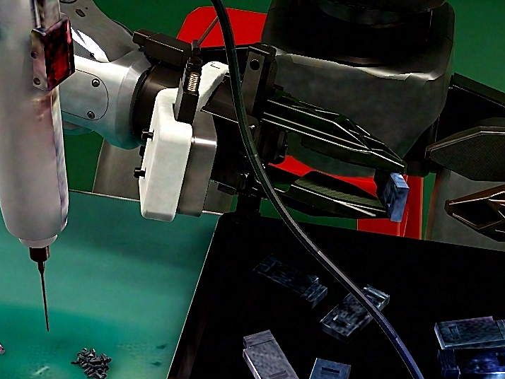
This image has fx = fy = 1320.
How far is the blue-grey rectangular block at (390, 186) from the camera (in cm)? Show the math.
True size ≈ 2.0 cm
Edges: (386, 212), (393, 172)
Size in the image = √((393 - 386)² + (212 - 172)²) = 41 px
Distance from the camera = focal length × true size / size in the image = 1320 × 2.0 / 41 = 64.4 cm
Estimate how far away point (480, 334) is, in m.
0.72
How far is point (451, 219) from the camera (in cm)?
91.8
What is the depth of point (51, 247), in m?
0.76
